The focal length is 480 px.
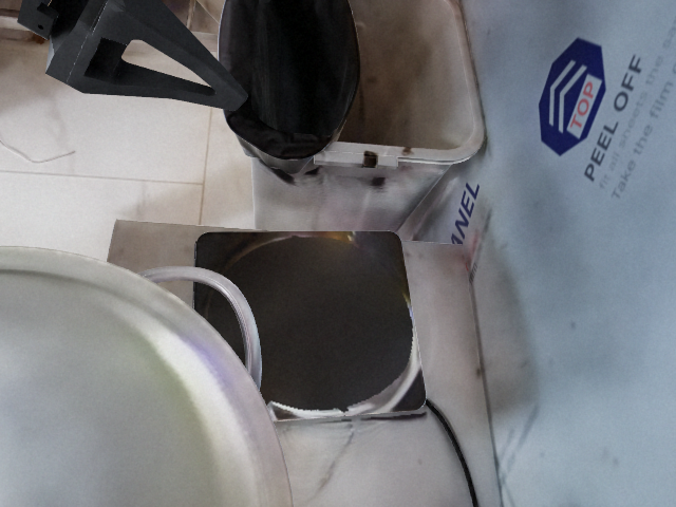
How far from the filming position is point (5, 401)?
207 mm

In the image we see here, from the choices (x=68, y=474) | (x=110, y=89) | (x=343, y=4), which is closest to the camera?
(x=68, y=474)

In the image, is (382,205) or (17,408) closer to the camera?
(17,408)

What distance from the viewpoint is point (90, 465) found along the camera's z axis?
0.201 metres

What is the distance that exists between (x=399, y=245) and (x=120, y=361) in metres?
0.583

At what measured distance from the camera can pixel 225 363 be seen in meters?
0.231

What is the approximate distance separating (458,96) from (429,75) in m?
0.165

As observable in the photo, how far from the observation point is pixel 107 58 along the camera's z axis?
0.736 ft

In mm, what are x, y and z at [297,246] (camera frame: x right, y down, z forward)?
(-62, -10, 737)

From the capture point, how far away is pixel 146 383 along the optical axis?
221mm

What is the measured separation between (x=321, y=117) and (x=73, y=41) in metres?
0.933

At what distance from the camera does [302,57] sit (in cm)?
101.6

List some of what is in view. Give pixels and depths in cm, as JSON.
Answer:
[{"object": "large metal pot", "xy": [229, 287], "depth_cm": 26.7}, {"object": "black power cord", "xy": [450, 434], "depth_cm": 70.5}]

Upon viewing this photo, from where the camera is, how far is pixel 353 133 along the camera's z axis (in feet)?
4.173

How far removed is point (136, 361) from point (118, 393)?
0.016 m

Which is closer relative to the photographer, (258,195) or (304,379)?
(304,379)

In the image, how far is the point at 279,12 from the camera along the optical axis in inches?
36.42

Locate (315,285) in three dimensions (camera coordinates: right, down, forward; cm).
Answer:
(-3.4, 4.8, 71.5)
